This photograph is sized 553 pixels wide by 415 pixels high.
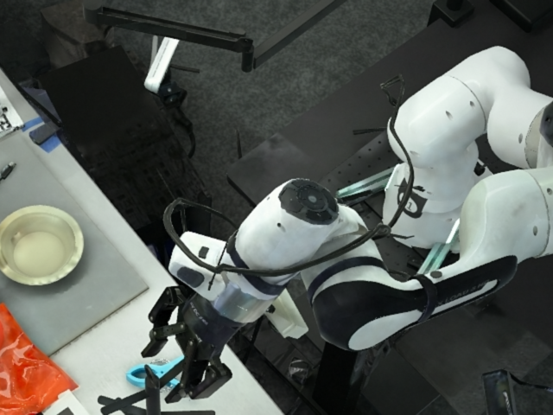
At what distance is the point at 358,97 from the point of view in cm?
249.7

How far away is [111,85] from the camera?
9.644 ft

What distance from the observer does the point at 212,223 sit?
124.24 inches

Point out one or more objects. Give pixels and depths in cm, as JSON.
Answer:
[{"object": "orange plastic bag", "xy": [9, 379], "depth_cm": 222.6}, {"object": "black cable", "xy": [1, 175], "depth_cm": 242.8}, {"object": "cream dish", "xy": [58, 238], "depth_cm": 237.8}]

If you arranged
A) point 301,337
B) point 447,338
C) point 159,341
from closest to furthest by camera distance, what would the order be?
point 159,341 → point 447,338 → point 301,337

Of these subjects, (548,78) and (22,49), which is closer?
(548,78)

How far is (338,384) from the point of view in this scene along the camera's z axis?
9.257 feet

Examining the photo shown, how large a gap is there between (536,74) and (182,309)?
1.17 m

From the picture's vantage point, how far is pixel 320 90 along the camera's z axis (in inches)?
137.89

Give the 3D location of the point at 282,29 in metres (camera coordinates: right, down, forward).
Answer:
(0.009, -0.277, 2.101)

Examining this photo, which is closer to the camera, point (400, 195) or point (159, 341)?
point (159, 341)

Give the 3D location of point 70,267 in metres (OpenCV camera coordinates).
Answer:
(-0.355, 0.103, 2.310)

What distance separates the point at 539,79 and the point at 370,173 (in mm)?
403

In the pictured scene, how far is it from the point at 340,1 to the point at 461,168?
0.33m

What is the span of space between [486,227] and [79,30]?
188.5 cm

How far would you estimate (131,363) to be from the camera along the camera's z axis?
2.28 m

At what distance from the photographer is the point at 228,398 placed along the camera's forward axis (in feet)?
7.41

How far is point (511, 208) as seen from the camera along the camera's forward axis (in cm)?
161.6
